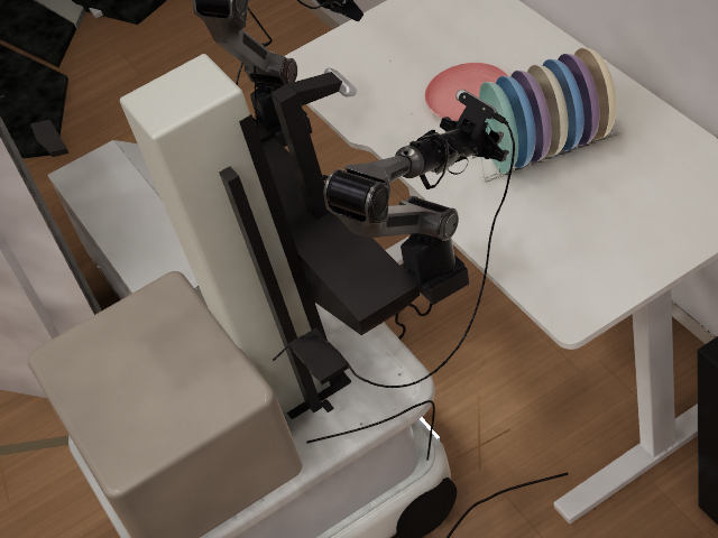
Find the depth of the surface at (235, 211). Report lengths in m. 2.43 m
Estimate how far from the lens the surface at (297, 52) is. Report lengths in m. 3.25 m
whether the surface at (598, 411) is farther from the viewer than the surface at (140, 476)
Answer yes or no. yes
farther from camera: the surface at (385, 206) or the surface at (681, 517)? the surface at (681, 517)
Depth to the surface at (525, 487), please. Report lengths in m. 3.15 m
